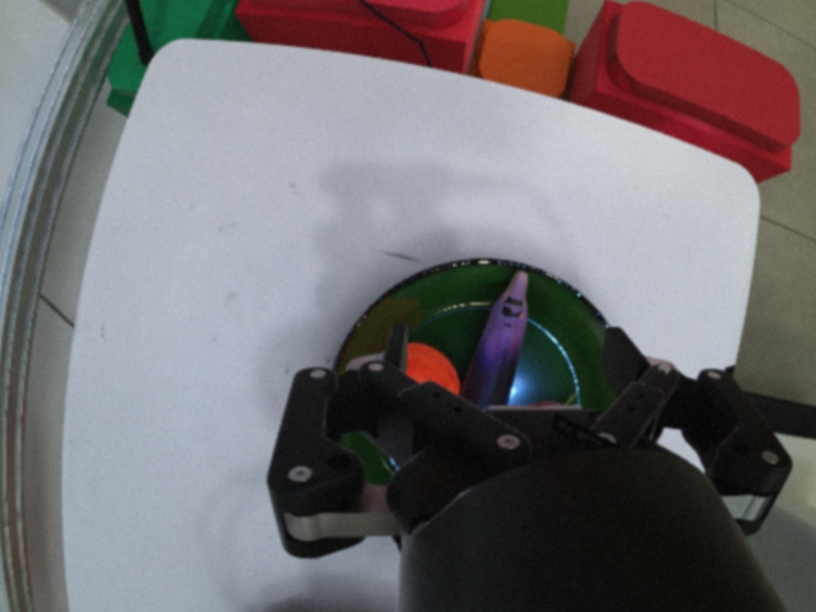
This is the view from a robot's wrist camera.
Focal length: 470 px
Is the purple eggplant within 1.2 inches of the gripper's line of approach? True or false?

false

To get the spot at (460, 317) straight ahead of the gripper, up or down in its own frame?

down

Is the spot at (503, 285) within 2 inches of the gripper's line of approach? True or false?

true

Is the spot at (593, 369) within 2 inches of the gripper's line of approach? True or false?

false

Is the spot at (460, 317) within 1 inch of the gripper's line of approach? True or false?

false

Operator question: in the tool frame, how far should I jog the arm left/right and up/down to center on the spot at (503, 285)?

right by 0.6 inches / down by 0.8 inches

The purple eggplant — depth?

12.2 inches

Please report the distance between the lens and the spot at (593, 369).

13.1 inches

